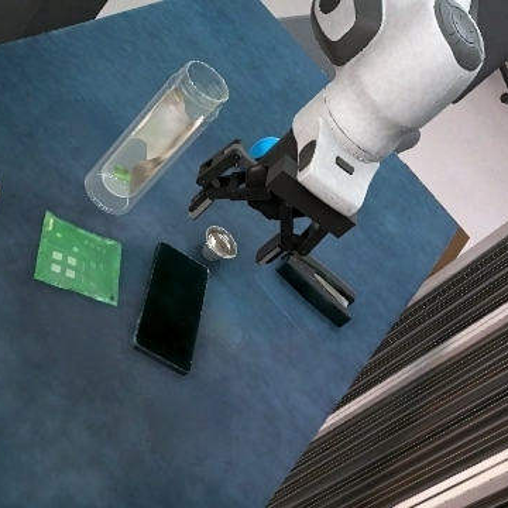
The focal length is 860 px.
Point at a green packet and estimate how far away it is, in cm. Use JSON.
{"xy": [76, 261], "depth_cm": 90.2}
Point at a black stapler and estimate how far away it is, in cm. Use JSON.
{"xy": [328, 284], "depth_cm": 114.3}
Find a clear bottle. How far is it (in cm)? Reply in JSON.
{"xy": [192, 102], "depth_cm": 86.8}
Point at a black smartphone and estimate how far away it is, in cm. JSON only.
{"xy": [164, 313], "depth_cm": 93.6}
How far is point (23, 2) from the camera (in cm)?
127.2
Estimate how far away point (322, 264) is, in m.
1.150
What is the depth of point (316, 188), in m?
0.766
